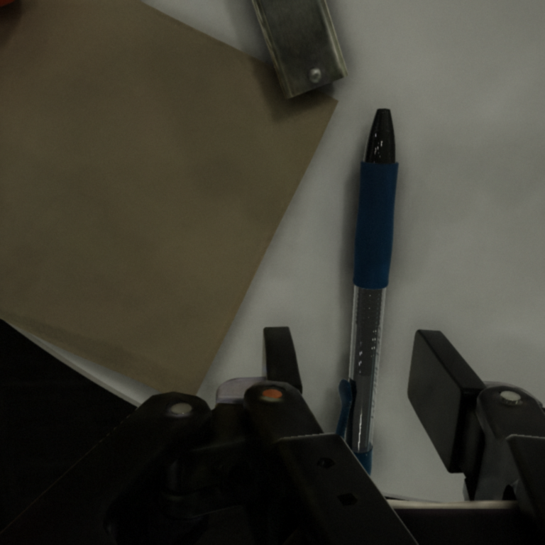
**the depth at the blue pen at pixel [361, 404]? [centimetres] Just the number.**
20.0

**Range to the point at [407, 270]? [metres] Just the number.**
0.198

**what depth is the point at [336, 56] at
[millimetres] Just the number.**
168

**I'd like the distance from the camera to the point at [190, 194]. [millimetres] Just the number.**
185

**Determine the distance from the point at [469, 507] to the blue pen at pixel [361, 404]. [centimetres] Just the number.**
10.5

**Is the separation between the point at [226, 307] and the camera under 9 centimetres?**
Nope

